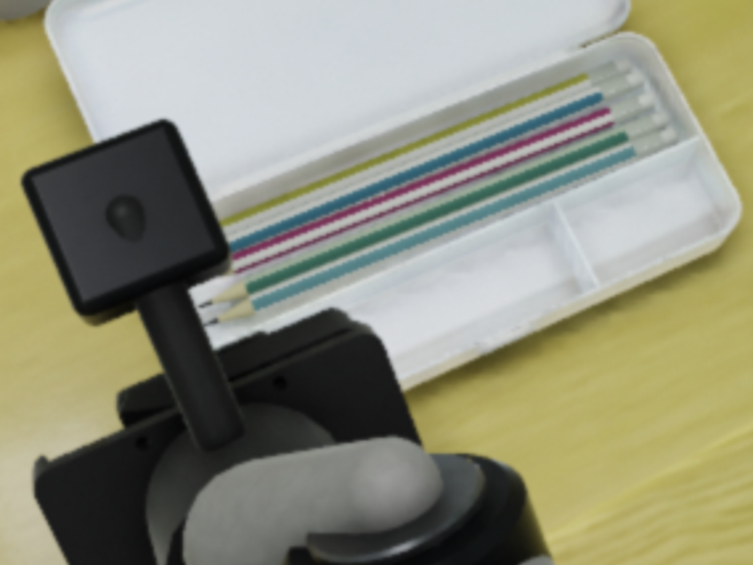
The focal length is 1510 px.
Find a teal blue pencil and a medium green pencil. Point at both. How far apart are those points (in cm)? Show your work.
Teal blue pencil: pixel (542, 189), depth: about 56.5 cm
Medium green pencil: pixel (571, 157), depth: about 57.1 cm
Difference in the image plane: about 1.6 cm
Depth difference = 57.1 - 56.5 = 0.6 cm
Distance = sqrt(difference in the image plane^2 + depth difference^2) = sqrt(1.6^2 + 0.6^2) = 1.7 cm
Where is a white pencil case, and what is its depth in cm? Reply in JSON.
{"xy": [497, 9], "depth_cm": 57.7}
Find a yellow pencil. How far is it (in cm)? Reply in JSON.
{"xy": [327, 184], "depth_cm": 55.6}
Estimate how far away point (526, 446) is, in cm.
54.2
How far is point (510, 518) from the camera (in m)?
0.33
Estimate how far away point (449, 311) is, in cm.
55.3
